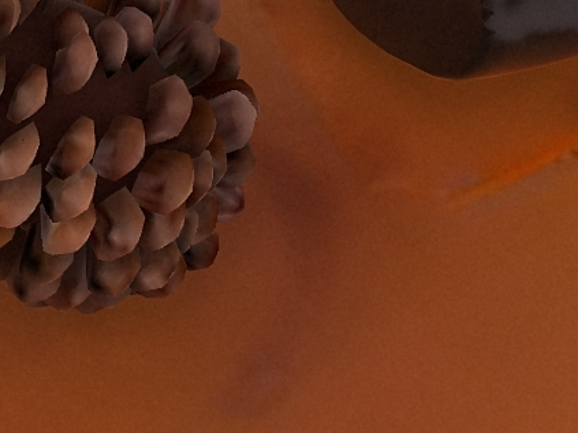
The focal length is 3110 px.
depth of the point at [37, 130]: 20.3 inches
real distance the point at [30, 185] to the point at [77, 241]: 0.5 inches
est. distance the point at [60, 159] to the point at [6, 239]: 0.7 inches
